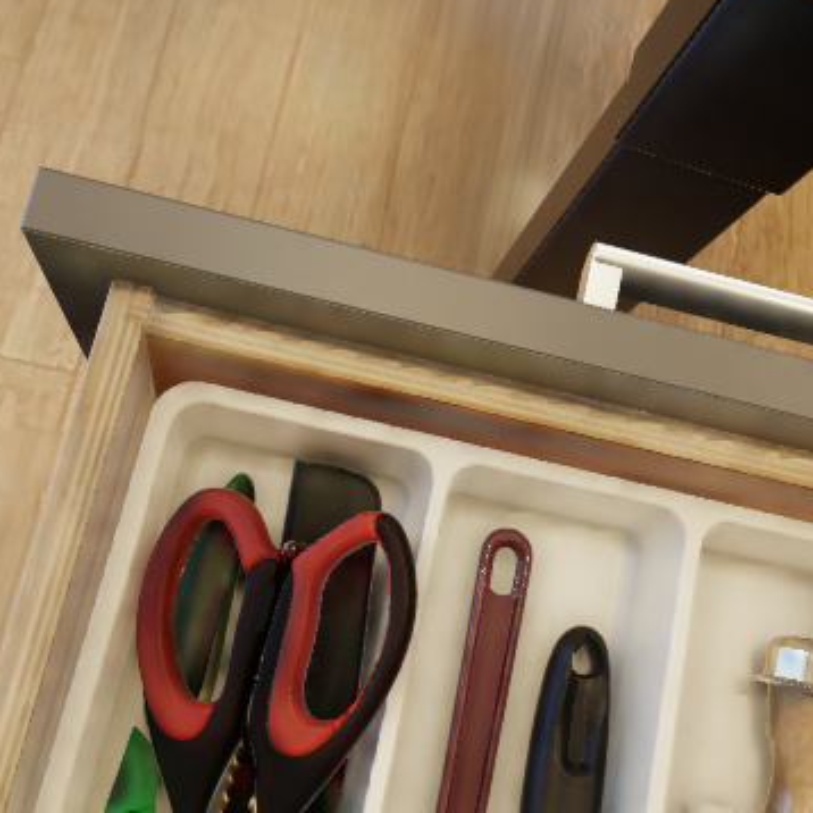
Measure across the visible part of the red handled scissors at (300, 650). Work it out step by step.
True size ≈ 9.2 cm
Endpoints: (136, 650), (408, 650)
Apparent size = 408 − 136 = 272 px
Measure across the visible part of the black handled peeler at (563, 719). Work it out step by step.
True size ≈ 2.7 cm
Endpoints: (534, 716), (610, 724)
Apparent size = √((610 − 534)² + (724 − 716)²) = 76 px
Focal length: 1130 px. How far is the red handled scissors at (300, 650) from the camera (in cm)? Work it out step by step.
Depth = focal length × true size / apparent size = 1130 × 9.2 / 272 = 38.2 cm
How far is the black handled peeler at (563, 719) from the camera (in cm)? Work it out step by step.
Depth = focal length × true size / apparent size = 1130 × 2.7 / 76 = 40.1 cm
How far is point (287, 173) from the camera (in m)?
1.253
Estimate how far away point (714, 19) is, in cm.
49.1
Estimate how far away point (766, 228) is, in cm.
135.0
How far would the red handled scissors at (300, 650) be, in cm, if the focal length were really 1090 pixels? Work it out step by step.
Depth = focal length × true size / apparent size = 1090 × 9.2 / 272 = 36.9 cm
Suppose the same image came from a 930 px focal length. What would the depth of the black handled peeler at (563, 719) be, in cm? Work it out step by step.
Depth = focal length × true size / apparent size = 930 × 2.7 / 76 = 33.0 cm
